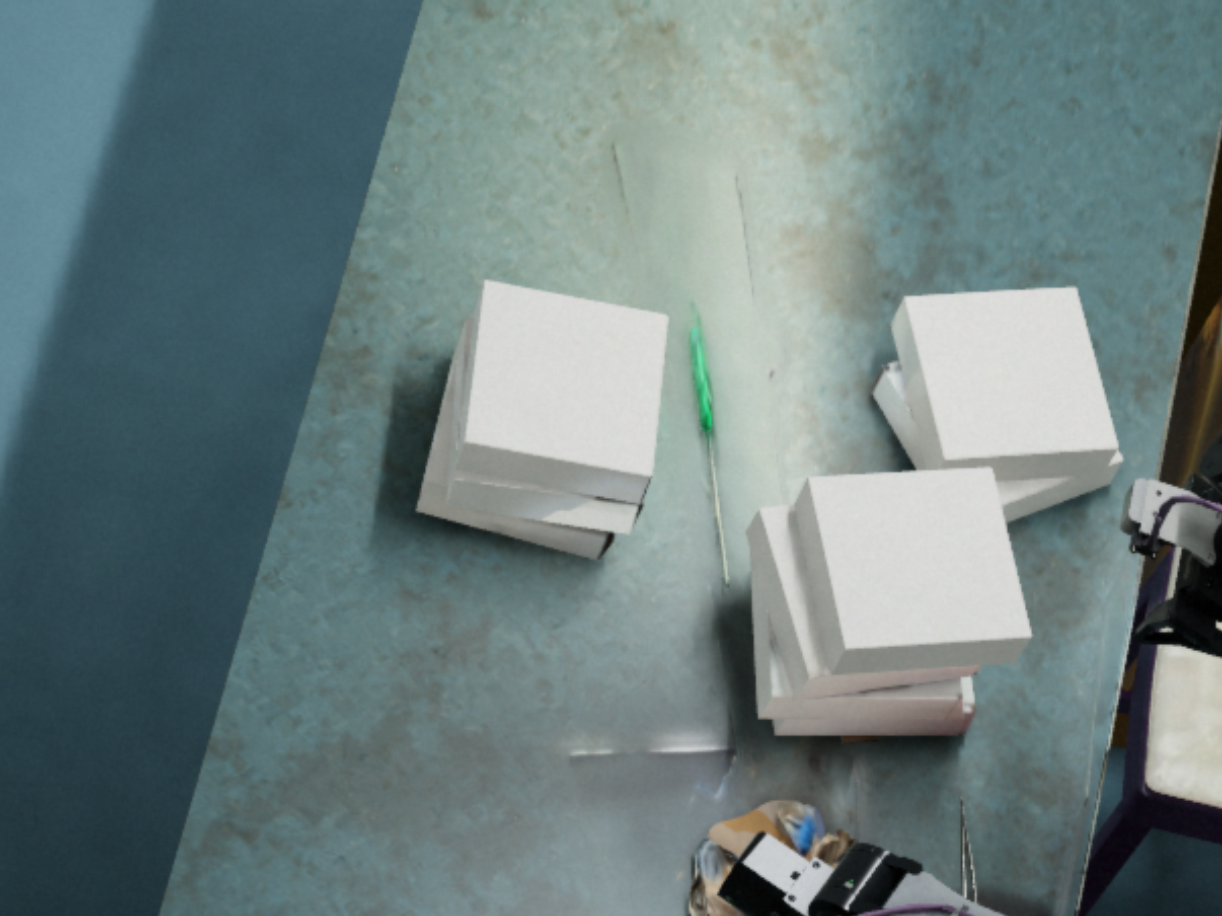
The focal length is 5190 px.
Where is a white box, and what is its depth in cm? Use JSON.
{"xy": [1036, 347], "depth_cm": 464.6}
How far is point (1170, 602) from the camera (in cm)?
420.2
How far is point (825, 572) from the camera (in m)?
4.371
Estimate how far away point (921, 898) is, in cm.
410.4
